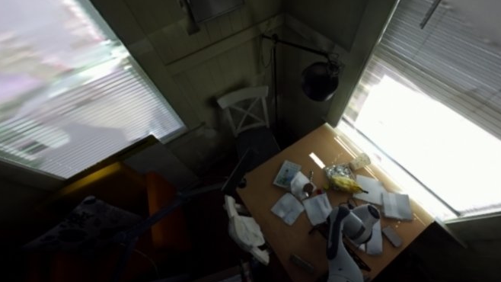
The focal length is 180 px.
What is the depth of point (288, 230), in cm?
108.9
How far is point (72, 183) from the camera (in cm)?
121.9
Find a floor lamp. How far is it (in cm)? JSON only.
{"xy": [322, 78], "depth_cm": 86.1}
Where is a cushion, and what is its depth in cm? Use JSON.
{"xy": [67, 236], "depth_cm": 119.9}
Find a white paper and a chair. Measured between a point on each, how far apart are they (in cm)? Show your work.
White paper: at (285, 206), depth: about 114.2 cm
Chair: at (256, 139), depth: about 171.7 cm
Gap across the image: about 52.0 cm
Depth gap = 171.7 - 114.2 = 57.5 cm
Straight-line distance = sqrt(gap across the image^2 + depth gap^2) = sqrt(52.0^2 + 57.5^2) = 77.5 cm
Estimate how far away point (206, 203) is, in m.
1.96
